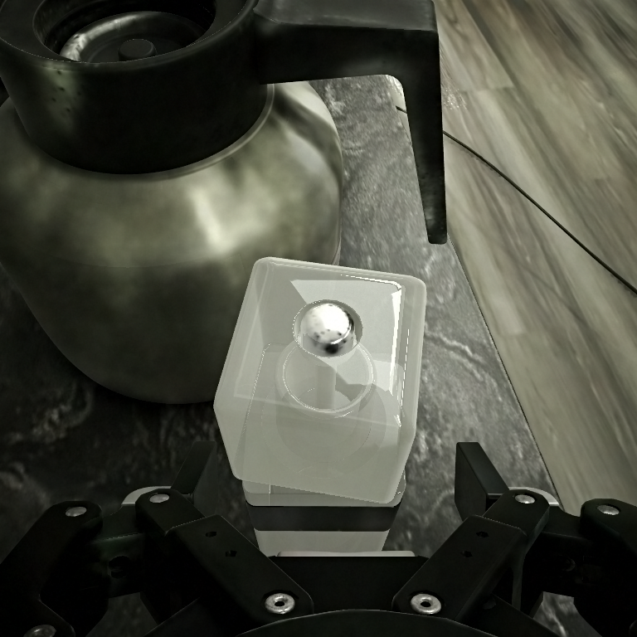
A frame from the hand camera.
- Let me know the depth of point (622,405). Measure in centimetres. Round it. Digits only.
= 127
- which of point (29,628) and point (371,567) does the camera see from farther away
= point (371,567)
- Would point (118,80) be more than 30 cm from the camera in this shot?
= no
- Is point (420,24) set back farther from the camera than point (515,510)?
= yes
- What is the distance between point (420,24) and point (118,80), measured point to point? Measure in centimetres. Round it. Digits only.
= 10
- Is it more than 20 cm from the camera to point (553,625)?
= yes
